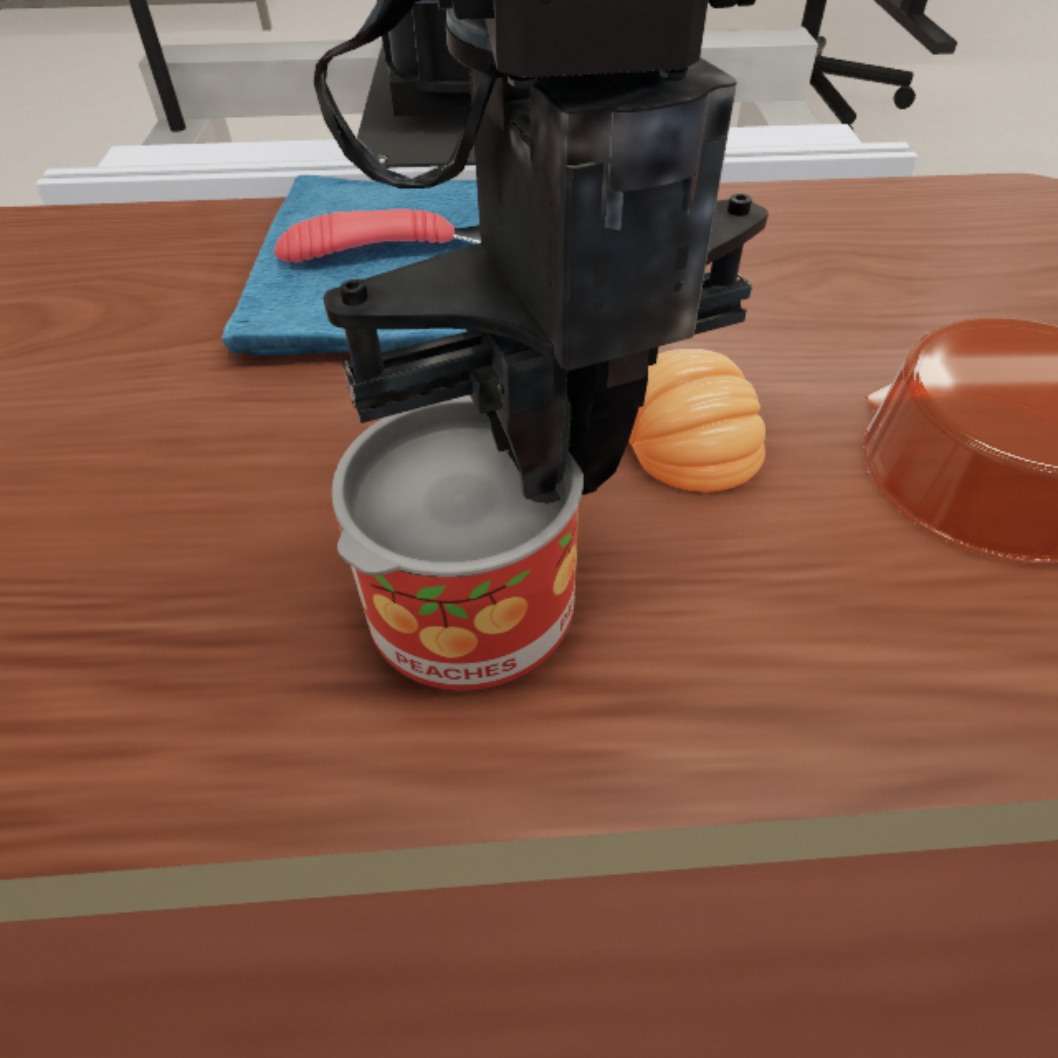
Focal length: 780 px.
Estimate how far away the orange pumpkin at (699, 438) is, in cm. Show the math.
True span ≈ 5.2 cm
Edge pixels: (686, 489), (721, 353)
Apparent span = sqrt((721 - 686)^2 + (489 - 353)^2) = 140 px
Distance from the camera = focal length * true span / apparent span = 780 * 5.2 / 140 = 29.0 cm
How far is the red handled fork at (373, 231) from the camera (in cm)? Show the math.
True span ≈ 7.8 cm
Edge pixels: (278, 241), (451, 223)
Apparent span = sqrt((451 - 278)^2 + (241 - 223)^2) = 174 px
Distance from the camera = focal length * true span / apparent span = 780 * 7.8 / 174 = 35.0 cm
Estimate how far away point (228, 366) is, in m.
0.328
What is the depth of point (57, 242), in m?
0.398
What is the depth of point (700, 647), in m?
0.234
